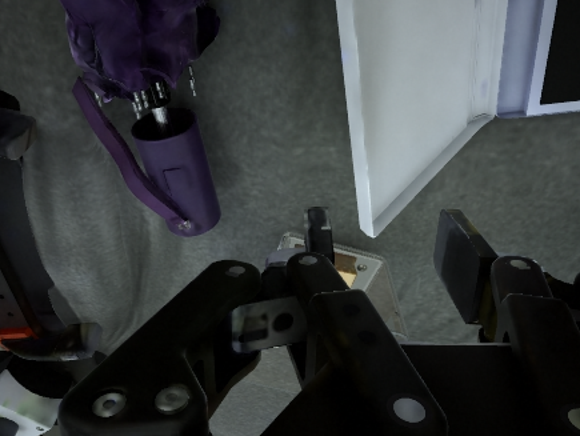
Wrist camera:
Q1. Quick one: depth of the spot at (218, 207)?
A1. The range from the camera to the spot at (218, 207) is 32.1 centimetres.

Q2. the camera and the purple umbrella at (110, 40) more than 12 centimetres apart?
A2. yes

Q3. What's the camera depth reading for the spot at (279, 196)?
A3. From the viewpoint of this photo, the spot at (279, 196) is 34.4 centimetres away.

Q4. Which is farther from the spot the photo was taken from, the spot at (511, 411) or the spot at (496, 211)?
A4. In this photo, of the spot at (511, 411) and the spot at (496, 211), the more distant one is the spot at (496, 211).

